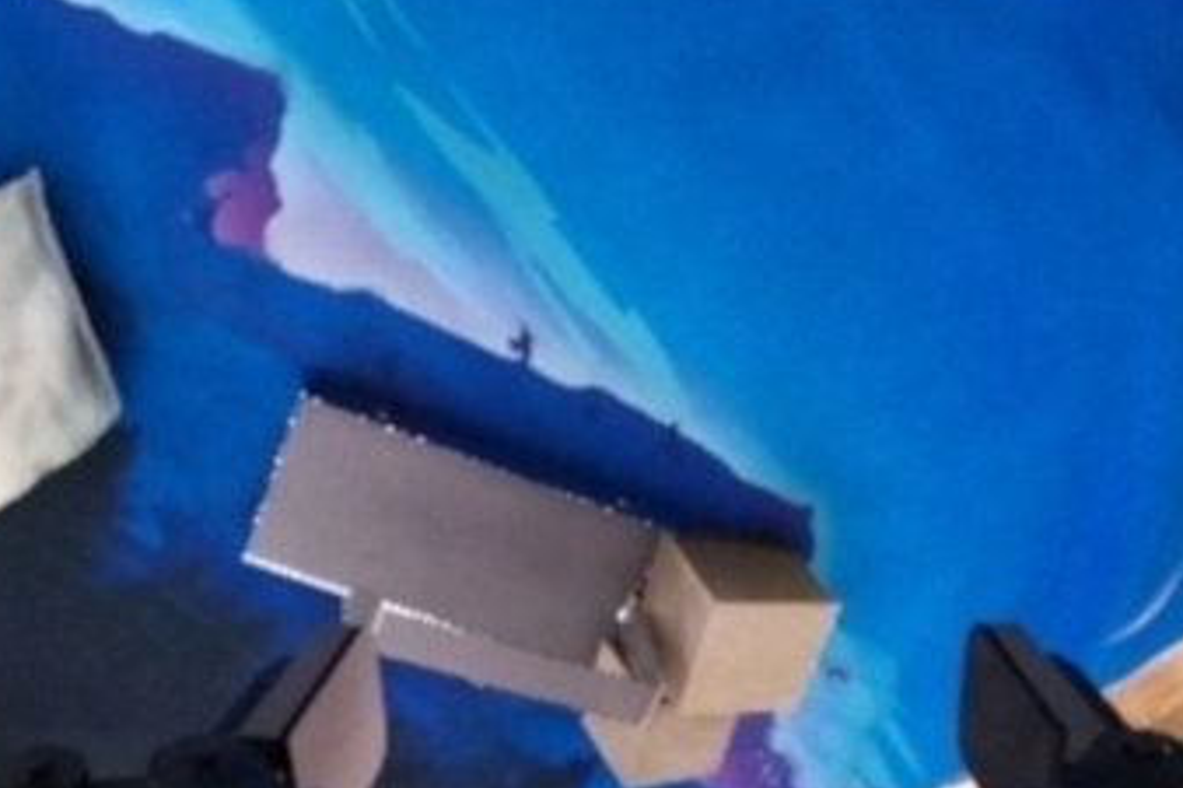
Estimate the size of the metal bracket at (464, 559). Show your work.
Real span ≈ 17.7 cm
Edge pixels: (270, 486), (646, 628)
Span in the image = √((646 - 270)² + (628 - 486)²) = 402 px
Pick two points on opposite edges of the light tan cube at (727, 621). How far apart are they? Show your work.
Real span ≈ 8.3 cm
Edge pixels: (644, 621), (832, 621)
Span in the image = 832 - 644 = 188 px
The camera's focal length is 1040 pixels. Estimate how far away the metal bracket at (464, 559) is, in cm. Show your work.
Distance from the camera = focal length × real span / span in the image = 1040 × 17.7 / 402 = 45.8 cm
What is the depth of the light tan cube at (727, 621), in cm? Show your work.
Distance from the camera = focal length × real span / span in the image = 1040 × 8.3 / 188 = 45.9 cm
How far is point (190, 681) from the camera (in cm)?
45.7
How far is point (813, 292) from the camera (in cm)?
43.1
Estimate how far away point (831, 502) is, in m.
0.480
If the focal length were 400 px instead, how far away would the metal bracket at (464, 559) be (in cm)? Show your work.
Distance from the camera = focal length × real span / span in the image = 400 × 17.7 / 402 = 17.6 cm
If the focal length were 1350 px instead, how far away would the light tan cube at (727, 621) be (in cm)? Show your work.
Distance from the camera = focal length × real span / span in the image = 1350 × 8.3 / 188 = 59.6 cm
